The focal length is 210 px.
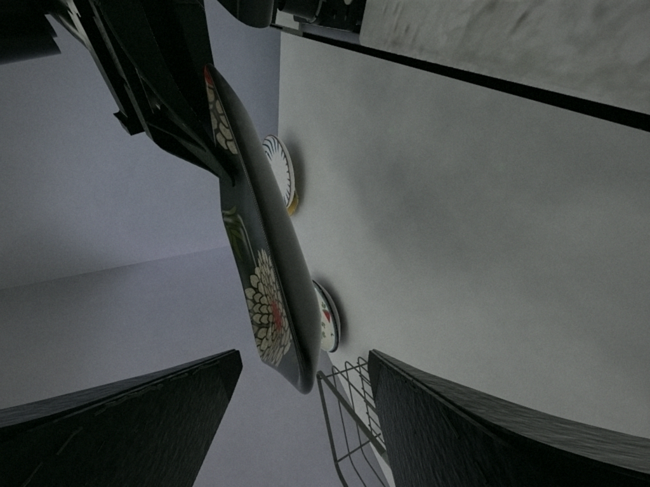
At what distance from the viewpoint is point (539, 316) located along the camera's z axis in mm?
180

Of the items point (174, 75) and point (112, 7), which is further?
point (174, 75)

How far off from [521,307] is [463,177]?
13.4 cm

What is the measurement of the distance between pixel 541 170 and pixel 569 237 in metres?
0.055

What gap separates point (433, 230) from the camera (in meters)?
0.252

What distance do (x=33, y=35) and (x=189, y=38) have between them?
11.7 centimetres

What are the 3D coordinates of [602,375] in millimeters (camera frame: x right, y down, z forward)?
(209, 99, 155)

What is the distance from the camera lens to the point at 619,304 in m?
0.142

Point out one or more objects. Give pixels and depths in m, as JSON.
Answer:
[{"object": "wire dish rack", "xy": [381, 450], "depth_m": 0.251}, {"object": "black square plate", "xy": [253, 248], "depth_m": 0.242}]

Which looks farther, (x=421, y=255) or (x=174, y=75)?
(x=421, y=255)

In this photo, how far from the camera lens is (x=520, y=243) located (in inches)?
7.14

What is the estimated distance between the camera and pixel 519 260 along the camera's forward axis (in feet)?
0.606

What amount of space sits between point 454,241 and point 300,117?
1.453 ft

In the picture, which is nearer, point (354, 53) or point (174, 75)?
point (174, 75)

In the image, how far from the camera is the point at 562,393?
178 mm

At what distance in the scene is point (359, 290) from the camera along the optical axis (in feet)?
1.388

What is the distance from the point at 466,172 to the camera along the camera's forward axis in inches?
8.16

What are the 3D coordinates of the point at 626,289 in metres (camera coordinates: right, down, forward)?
(0.201, 0.031, 0.138)
